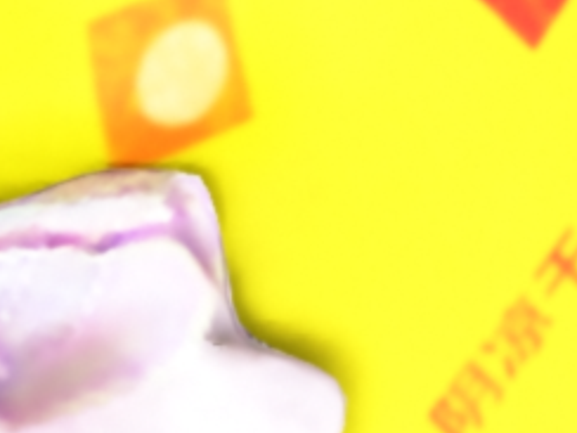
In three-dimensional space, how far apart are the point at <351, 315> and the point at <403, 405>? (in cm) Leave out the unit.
2.7
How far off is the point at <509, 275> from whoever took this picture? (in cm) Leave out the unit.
75.4
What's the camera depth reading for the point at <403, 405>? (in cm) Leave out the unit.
74.6
